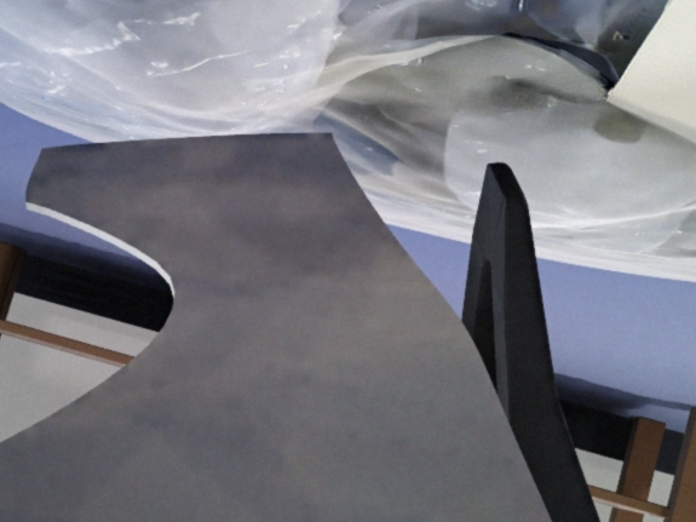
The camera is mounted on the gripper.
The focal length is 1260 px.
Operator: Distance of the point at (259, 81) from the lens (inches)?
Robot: Approx. 23.0 inches
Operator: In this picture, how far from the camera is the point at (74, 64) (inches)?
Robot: Approx. 26.3 inches
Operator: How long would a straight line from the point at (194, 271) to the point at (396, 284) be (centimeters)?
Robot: Approx. 2.7 centimeters
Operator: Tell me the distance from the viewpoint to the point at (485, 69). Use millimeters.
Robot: Approx. 633 millimeters
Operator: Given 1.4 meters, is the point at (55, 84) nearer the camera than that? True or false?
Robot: True
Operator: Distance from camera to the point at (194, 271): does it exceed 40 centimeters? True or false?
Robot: False
